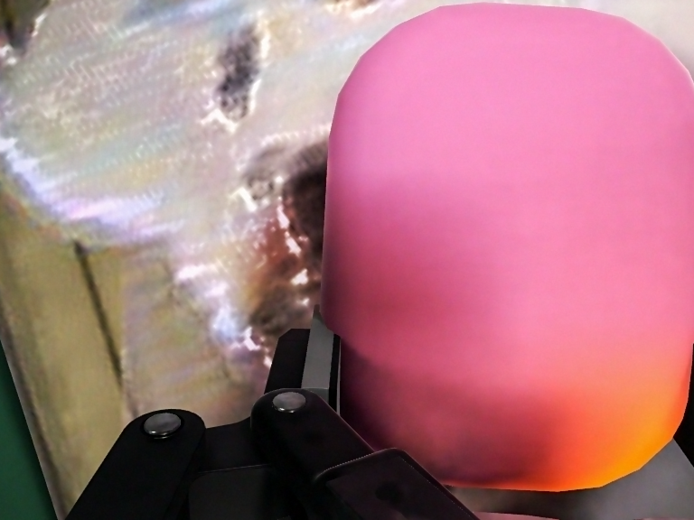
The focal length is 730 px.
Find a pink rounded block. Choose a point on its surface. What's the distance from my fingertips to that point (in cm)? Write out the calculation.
Where the fingertips would meet: pixel (494, 338), depth ≈ 16.9 cm
Pink rounded block: pixel (574, 256), depth ≈ 13.9 cm
Ahead = object depth - fingertip depth = 13.9 - 16.9 = -3.0 cm
Right of the fingertips ≈ 1.0 cm
Down from the fingertips ≈ -1.9 cm
Distance = √(ahead² + right² + down²) = √((-3.0)² + 1.0² + (-1.9)²) = 3.7 cm
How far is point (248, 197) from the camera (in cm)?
19.2
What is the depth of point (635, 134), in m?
0.140
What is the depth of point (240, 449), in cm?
11.2
